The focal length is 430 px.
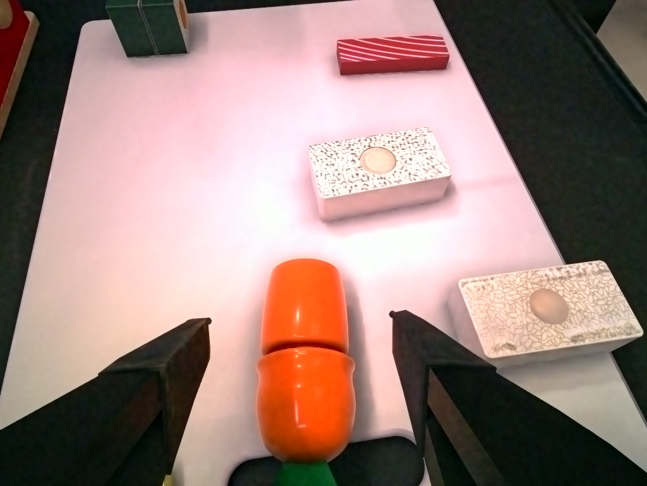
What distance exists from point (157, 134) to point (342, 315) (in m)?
0.17

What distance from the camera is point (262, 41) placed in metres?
0.32

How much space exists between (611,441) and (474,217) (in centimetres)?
11.9

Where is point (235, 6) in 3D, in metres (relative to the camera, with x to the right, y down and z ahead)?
(-0.072, -0.193, 0.349)

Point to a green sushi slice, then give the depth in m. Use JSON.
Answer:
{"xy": [160, 24], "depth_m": 0.286}

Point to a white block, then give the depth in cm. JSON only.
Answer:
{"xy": [505, 314], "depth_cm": 18.3}

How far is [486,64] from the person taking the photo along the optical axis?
0.31 m

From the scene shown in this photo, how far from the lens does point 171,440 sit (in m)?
0.10

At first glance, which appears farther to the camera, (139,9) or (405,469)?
(139,9)

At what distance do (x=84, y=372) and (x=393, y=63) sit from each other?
0.26 metres

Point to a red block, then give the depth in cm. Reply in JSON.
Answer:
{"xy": [354, 63], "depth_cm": 28.9}

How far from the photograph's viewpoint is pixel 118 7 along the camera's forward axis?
274 millimetres

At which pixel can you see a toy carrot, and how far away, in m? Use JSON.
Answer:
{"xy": [318, 415], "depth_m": 0.147}

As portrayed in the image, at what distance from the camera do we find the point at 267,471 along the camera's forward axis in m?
0.18

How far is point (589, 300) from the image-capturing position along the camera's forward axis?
0.613 feet

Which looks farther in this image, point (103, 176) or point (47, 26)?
point (47, 26)

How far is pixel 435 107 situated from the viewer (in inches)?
11.07

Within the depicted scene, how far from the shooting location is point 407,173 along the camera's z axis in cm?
22.4

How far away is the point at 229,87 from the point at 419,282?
184 mm

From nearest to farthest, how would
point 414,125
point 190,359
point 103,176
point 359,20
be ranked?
point 190,359 → point 103,176 → point 414,125 → point 359,20

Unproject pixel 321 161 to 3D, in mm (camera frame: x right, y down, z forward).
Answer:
(-1, -43, 227)
